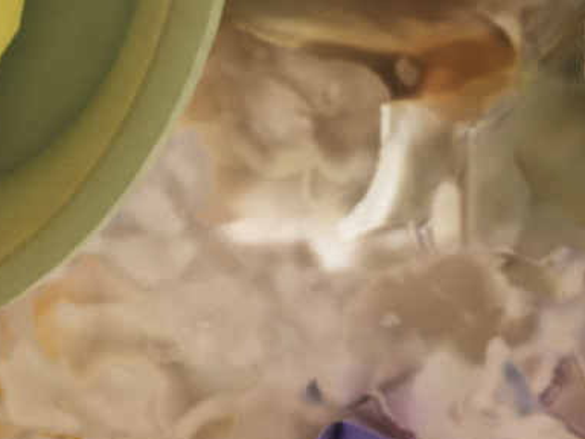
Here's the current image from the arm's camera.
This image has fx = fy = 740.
Straight-line distance, the surface at x=11, y=108 to the surface at x=98, y=188: 10.1 centimeters.
The surface at x=175, y=116 has a depth from the camera of 20.5 centimeters.
In this image, the depth of the surface at x=11, y=108 is roughly 28.1 centimeters.
